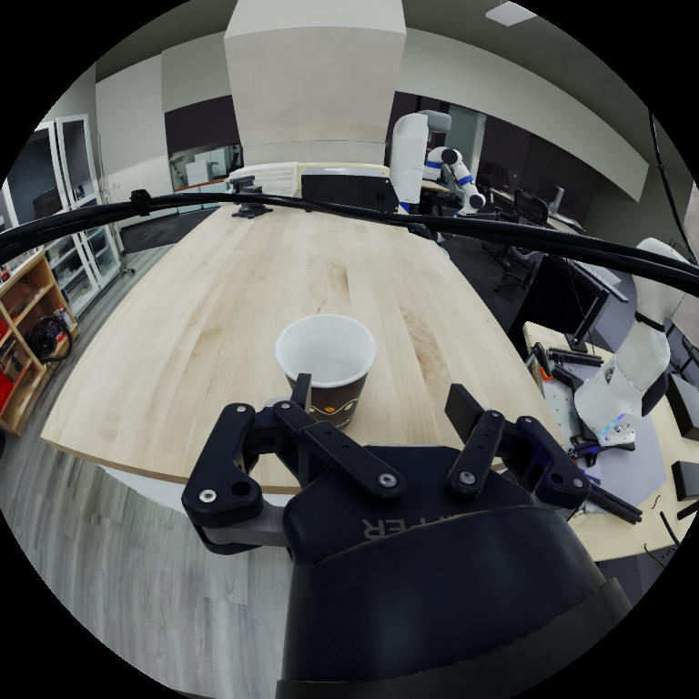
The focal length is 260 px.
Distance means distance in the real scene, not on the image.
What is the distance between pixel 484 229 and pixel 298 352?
21.9cm

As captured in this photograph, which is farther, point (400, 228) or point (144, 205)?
point (400, 228)

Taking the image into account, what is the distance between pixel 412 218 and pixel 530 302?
65.99 inches

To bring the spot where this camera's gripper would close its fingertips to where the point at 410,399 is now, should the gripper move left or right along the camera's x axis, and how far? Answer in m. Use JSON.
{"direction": "right", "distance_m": 0.057}

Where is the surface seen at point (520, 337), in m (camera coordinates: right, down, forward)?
(1.121, -0.081, 1.490)

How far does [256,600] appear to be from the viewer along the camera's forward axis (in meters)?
0.637

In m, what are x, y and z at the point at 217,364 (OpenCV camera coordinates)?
(-0.187, 0.021, 0.344)

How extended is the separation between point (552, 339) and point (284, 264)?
778mm

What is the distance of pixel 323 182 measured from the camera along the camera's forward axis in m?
0.787

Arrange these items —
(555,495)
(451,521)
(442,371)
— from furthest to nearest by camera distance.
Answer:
(442,371), (555,495), (451,521)

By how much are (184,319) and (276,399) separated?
39.6cm

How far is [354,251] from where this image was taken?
24.45 inches

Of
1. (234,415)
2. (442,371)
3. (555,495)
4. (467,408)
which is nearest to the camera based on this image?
(555,495)

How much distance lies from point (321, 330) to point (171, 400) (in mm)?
228

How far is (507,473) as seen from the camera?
3.454 ft

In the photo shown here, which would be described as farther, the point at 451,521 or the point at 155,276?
the point at 155,276

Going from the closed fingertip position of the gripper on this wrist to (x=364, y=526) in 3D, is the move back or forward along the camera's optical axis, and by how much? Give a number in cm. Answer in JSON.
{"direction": "back", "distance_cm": 11.1}

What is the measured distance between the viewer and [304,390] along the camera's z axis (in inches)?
5.12

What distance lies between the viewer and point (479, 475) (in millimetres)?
69

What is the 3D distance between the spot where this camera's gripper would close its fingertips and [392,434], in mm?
139

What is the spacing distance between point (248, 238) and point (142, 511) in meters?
1.269

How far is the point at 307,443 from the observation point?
0.087m

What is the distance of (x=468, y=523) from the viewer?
0.034 metres

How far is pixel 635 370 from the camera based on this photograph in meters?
0.275

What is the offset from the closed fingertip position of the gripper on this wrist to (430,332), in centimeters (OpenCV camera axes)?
(11.2, -5.0, 24.4)

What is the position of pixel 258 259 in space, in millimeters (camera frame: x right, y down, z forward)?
(-214, -212, 577)

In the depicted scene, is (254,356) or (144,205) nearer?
(144,205)
